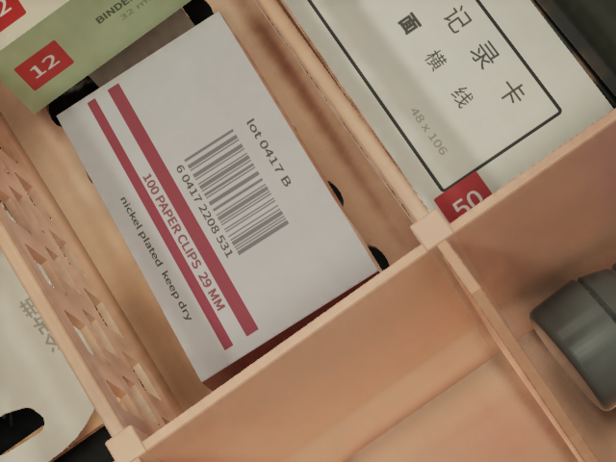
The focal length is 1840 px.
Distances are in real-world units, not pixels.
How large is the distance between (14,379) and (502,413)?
0.129 metres

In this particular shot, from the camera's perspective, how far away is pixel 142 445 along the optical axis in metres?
0.391

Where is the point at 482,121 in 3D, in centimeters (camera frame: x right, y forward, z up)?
(4.2, 44.8, 2.7)

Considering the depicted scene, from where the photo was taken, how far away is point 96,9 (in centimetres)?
47.3

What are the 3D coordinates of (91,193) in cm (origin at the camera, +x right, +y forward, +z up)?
(-6.0, 51.3, 1.0)

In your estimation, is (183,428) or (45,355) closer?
(183,428)

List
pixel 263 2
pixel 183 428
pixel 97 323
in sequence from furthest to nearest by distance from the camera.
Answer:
pixel 97 323, pixel 263 2, pixel 183 428

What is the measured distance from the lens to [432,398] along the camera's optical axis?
46.8cm

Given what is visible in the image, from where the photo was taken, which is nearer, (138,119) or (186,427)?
(186,427)

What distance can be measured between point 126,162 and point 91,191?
0.106 feet

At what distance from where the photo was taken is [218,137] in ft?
1.573

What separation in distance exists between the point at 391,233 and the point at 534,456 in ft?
0.233

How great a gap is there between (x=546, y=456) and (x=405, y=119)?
9.0 centimetres

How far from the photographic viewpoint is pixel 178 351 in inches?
19.30

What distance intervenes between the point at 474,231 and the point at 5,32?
5.64 inches

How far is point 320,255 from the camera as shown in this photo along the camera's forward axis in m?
0.461

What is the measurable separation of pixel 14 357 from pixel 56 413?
0.020 metres

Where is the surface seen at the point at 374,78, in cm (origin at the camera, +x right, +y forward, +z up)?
(1.7, 45.9, 3.8)

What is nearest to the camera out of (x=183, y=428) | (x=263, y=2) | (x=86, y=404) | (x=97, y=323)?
(x=183, y=428)

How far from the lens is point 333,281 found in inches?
18.01

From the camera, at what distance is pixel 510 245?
412 millimetres

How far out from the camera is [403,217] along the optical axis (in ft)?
1.593

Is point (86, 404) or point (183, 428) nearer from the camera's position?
point (183, 428)
